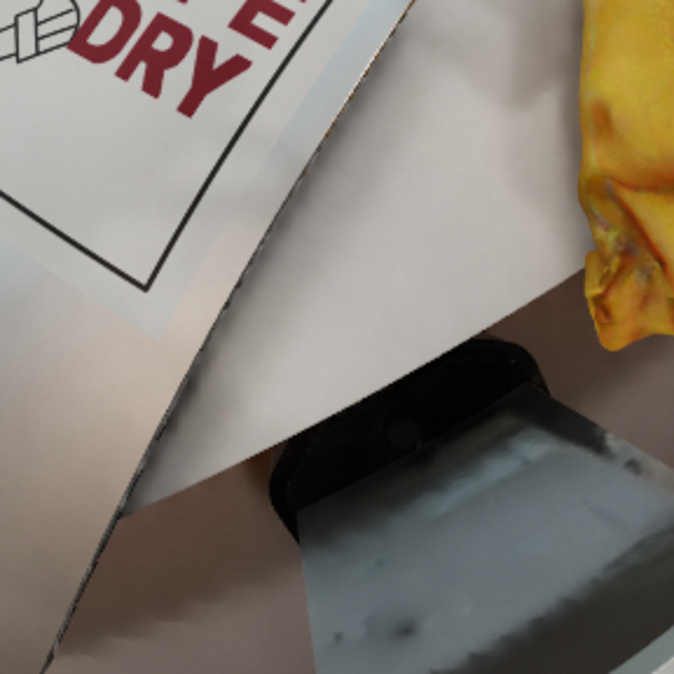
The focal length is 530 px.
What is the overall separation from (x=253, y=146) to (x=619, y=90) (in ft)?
0.255

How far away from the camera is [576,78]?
12.2 cm

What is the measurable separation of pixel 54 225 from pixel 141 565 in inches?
39.54

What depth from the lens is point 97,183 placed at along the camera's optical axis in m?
0.094

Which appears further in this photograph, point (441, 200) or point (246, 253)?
point (441, 200)

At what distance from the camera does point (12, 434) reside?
10.0 cm

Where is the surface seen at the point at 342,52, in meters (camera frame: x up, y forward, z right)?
(0.056, 0.095, 0.001)

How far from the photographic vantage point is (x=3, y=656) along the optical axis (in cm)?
10.8

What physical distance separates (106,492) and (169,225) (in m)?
0.058

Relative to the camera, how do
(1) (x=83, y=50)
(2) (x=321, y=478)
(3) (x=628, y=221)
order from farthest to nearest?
(2) (x=321, y=478) > (3) (x=628, y=221) > (1) (x=83, y=50)

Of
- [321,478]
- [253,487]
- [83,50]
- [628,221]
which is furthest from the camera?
[253,487]

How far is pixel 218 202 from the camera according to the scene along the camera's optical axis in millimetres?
97

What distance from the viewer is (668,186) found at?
0.326ft

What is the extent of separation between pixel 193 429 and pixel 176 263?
1.84 inches

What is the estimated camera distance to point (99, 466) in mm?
103

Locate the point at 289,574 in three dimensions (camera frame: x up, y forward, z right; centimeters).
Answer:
(-45.7, 95.1, -9.2)

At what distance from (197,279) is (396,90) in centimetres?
6.7

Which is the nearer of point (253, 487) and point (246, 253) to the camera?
point (246, 253)

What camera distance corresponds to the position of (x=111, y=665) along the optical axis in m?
0.957

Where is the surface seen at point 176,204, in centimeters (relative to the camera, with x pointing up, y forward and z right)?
(2.5, 9.6, -3.1)

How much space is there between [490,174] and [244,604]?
1.033 m

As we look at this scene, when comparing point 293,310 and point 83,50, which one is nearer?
point 83,50

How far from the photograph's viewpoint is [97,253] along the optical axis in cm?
9.6
